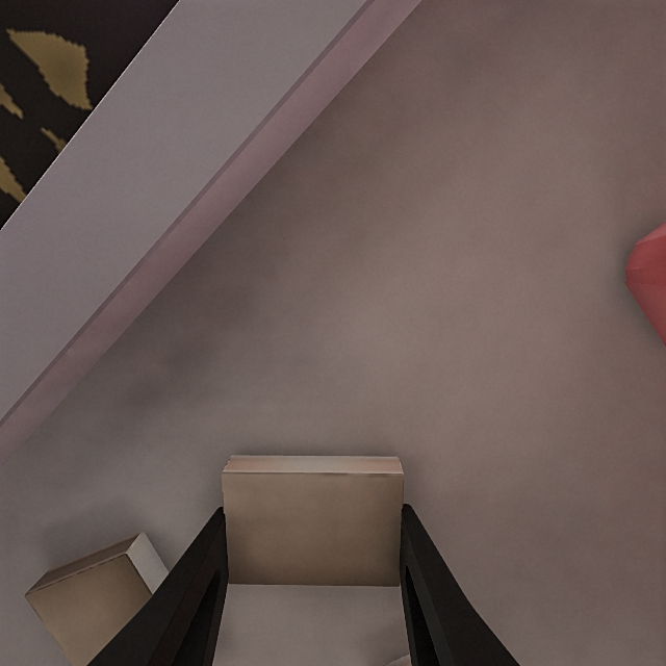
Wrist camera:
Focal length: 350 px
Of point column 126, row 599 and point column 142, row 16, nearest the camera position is point column 142, row 16.
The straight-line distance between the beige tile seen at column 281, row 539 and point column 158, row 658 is 4 centimeters.
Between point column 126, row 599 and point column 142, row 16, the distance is 15 centimeters.
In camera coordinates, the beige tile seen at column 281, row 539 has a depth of 10 centimeters.
